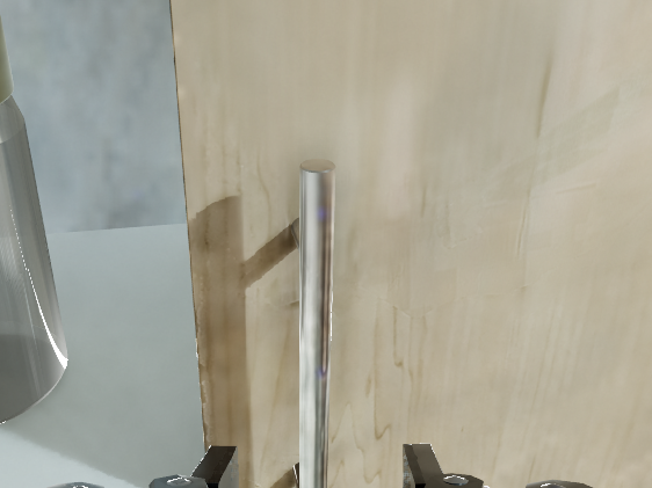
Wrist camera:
Of the two, the spot at (x=55, y=77) and the spot at (x=643, y=256), the one nearest the camera is the spot at (x=643, y=256).
From the viewpoint of this photo, the spot at (x=122, y=196) is 0.602m away.
Looking at the spot at (x=267, y=253) and the spot at (x=96, y=90), what sits nearer the lens is the spot at (x=267, y=253).
The camera's distance to the spot at (x=153, y=39) comes out to 0.551m.
The actual distance between the spot at (x=153, y=39) and the spot at (x=55, y=77) is close to 0.078m.
